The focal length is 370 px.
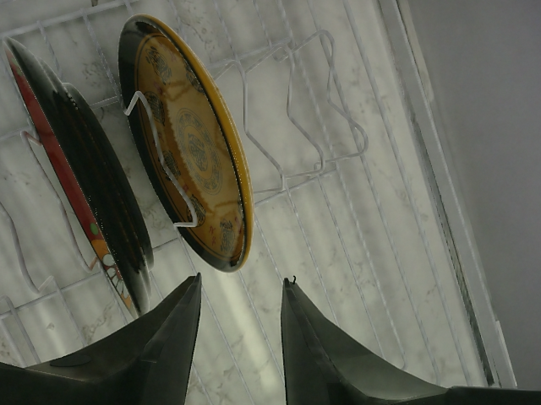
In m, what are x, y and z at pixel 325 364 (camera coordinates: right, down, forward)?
(0.011, 0.033, 0.075)

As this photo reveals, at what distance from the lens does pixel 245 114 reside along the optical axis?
0.225 meters

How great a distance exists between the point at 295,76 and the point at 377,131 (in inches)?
3.55

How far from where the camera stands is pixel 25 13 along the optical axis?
0.255 meters

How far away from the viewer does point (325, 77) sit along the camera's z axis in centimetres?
32.1

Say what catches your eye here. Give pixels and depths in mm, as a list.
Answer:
- red floral plate [113, 240]: 135 mm

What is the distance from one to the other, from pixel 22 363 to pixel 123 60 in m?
0.215

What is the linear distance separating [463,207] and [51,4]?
1.441 feet

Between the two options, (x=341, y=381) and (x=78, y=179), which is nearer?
(x=341, y=381)

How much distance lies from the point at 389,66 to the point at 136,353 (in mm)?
333

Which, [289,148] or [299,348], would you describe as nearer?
[299,348]

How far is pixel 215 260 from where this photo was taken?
0.777 ft

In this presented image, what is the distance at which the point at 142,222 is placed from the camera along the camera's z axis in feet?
0.544

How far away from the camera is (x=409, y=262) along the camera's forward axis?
0.357m

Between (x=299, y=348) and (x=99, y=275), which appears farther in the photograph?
(x=99, y=275)

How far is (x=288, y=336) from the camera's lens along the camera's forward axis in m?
0.118

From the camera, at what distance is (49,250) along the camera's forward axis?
0.269 meters

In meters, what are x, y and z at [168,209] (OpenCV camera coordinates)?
(-0.078, 0.005, 0.276)
